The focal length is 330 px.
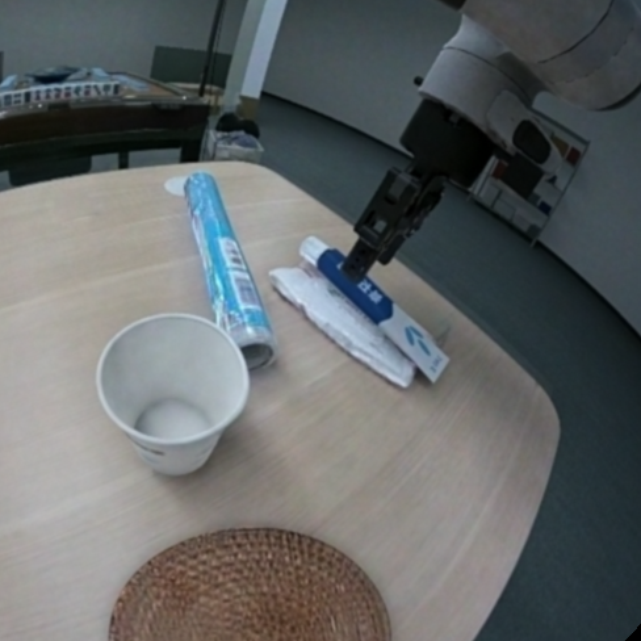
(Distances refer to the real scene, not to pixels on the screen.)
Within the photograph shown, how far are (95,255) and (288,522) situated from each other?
0.985 ft

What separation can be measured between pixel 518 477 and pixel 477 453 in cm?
5.7

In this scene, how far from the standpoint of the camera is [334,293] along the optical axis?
0.337 m

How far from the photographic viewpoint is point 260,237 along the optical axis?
1.311 feet

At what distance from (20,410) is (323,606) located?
0.751 ft

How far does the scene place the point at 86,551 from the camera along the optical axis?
0.119m

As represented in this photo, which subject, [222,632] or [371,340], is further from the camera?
[371,340]

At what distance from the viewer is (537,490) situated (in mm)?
253

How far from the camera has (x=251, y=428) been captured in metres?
0.219

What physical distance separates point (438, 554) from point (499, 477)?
0.105m

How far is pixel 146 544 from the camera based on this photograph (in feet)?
0.456

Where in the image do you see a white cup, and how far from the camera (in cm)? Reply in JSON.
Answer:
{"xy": [166, 361], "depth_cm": 18.1}

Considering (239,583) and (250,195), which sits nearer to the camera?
(239,583)

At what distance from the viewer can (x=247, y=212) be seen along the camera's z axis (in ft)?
1.433

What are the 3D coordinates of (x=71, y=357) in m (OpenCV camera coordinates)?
(-0.184, 0.032, 0.197)

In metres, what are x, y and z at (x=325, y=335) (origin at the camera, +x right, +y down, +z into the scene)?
(0.004, 0.014, 0.312)

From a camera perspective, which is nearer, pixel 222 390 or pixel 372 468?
pixel 222 390

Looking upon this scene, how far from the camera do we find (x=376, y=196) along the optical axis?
223mm
